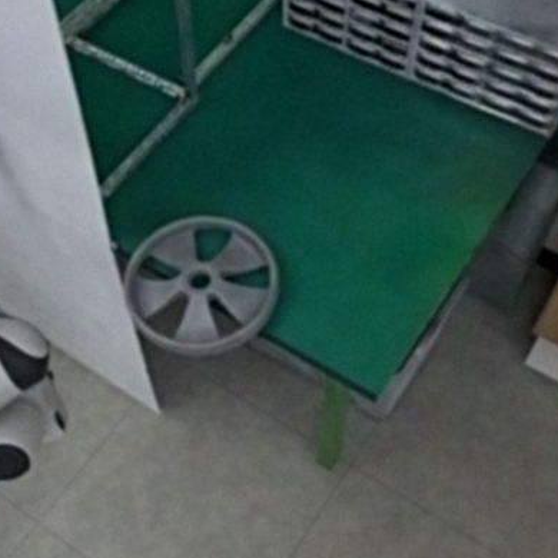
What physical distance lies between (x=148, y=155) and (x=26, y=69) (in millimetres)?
466

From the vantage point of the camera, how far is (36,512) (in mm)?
2268

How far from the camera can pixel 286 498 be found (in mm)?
2305

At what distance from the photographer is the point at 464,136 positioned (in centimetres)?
187.7

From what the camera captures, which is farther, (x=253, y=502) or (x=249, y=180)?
(x=253, y=502)

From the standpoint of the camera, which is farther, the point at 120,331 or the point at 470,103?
the point at 120,331

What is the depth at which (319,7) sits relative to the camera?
77.44 inches

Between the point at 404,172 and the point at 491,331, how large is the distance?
0.93m

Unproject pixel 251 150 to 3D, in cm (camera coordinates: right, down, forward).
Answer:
(-6.0, -27.2, 185.7)

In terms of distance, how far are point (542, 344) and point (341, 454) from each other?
2.046 feet

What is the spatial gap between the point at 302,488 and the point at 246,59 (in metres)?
1.12

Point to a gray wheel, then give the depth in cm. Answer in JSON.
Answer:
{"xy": [159, 245], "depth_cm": 170.2}

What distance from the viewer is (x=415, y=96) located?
194.4cm

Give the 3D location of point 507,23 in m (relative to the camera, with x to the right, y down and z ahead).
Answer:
(0.441, -0.496, 1.738)

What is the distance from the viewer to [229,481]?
2328mm

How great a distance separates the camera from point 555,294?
2.24m

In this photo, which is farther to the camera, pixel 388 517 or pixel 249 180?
pixel 388 517

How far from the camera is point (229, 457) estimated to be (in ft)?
7.76
